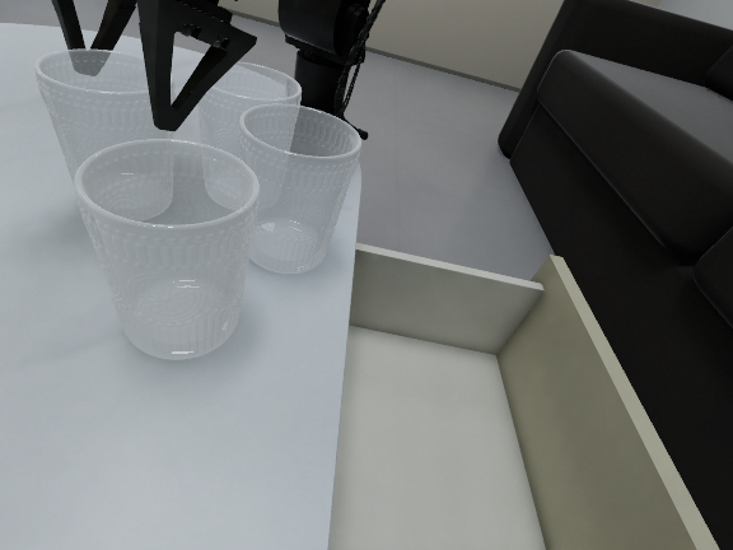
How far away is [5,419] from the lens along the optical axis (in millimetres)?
180

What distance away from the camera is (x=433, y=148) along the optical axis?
5.162 feet

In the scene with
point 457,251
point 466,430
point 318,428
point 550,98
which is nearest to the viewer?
point 318,428

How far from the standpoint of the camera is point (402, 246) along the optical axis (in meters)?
1.035

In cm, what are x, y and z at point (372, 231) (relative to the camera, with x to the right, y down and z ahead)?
(1.2, -11.4, 105.2)

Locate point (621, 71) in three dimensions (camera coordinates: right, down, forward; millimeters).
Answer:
(749, -599, 1239)

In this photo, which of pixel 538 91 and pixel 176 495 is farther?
pixel 538 91

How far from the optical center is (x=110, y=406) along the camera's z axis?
0.196 metres

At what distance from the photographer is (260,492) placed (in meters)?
0.187

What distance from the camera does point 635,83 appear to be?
1132mm

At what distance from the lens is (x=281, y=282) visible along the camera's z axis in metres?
0.292

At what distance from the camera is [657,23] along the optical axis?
1.334 m

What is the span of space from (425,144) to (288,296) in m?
1.428

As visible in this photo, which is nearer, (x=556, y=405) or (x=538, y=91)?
(x=556, y=405)

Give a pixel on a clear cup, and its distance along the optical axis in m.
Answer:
(306,148), 0.300 m

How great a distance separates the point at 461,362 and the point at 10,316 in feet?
1.409

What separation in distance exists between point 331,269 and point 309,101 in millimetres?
244

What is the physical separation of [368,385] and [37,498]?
1.021ft
